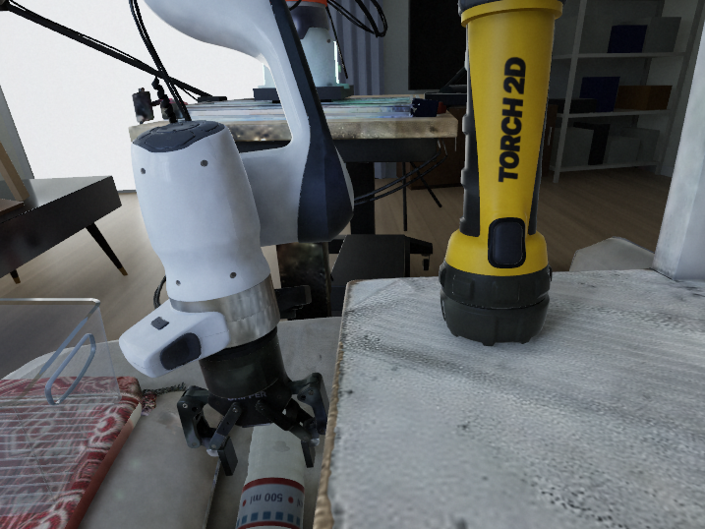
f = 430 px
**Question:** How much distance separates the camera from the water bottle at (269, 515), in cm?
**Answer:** 39.8 cm

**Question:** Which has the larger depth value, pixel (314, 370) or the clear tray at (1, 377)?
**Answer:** pixel (314, 370)

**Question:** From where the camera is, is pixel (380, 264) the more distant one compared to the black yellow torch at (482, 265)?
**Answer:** yes

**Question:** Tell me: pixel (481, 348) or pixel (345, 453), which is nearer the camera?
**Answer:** pixel (345, 453)

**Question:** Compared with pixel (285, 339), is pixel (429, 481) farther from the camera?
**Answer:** no

